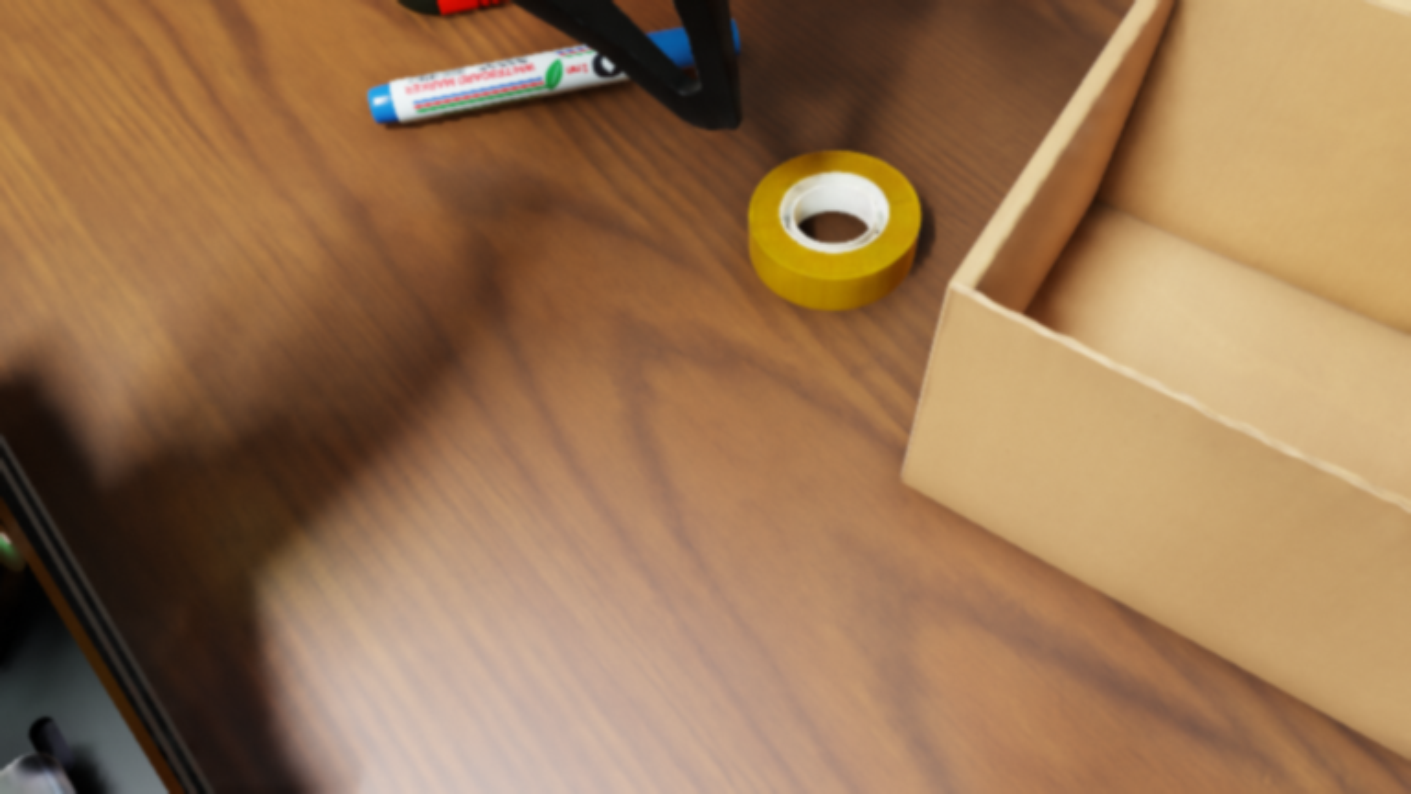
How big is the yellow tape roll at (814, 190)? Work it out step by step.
Actual span: about 5.4 cm
Edges: (749, 230), (918, 230)
Span in pixels = 918 - 749 = 169 px
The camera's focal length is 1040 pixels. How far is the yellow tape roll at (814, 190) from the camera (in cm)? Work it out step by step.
Depth = focal length * actual span / span in pixels = 1040 * 5.4 / 169 = 33.2 cm
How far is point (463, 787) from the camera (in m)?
0.272
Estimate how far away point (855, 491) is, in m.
0.310
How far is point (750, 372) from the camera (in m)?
0.332
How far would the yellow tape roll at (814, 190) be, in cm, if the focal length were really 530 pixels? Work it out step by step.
Depth = focal length * actual span / span in pixels = 530 * 5.4 / 169 = 16.9 cm
